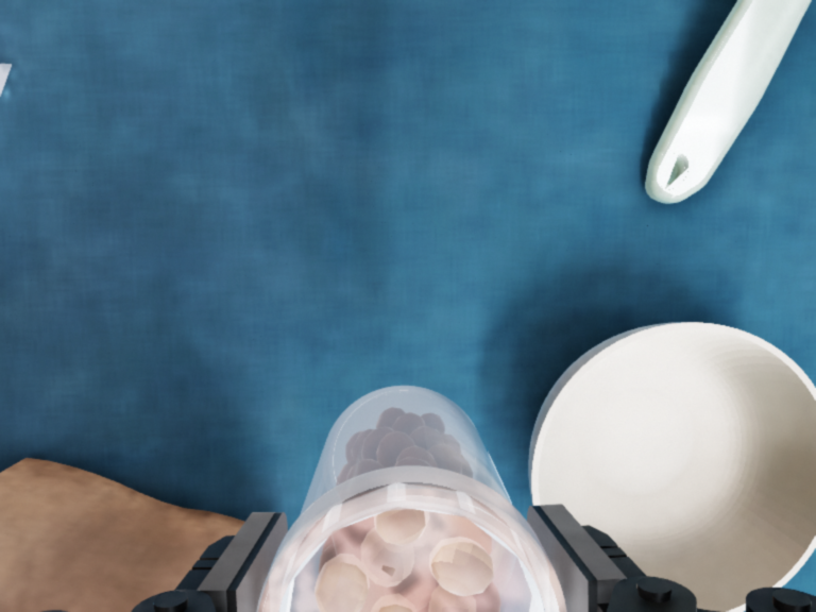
**Forward gap along the tool axis between gripper tips and the lint roller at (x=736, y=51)? A rough figure will do.**
0.14 meters

**The lint roller: lateral and vertical shift needed to align the TCP? A rough figure will do.**
Right 0.14 meters; up 0.15 meters

